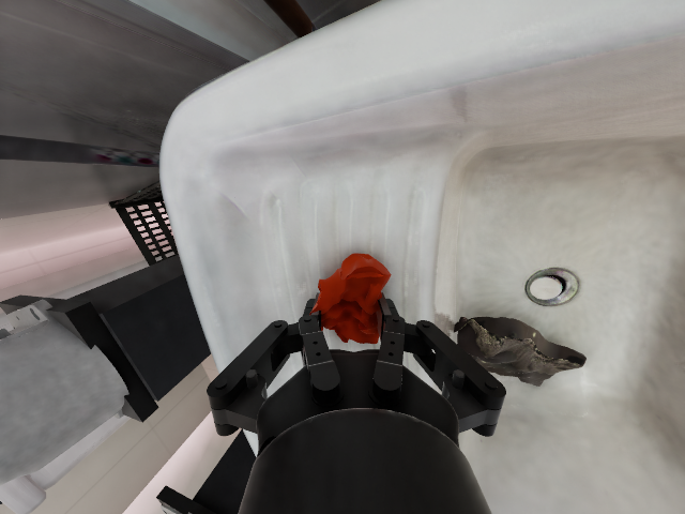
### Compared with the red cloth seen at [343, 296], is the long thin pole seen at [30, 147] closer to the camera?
No

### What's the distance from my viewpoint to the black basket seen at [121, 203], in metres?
0.74 m

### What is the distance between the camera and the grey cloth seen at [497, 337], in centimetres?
32 cm

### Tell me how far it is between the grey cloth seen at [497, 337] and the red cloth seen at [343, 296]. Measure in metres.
0.27 m

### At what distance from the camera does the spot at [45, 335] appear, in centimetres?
25 cm

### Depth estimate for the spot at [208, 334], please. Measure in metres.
0.19 m

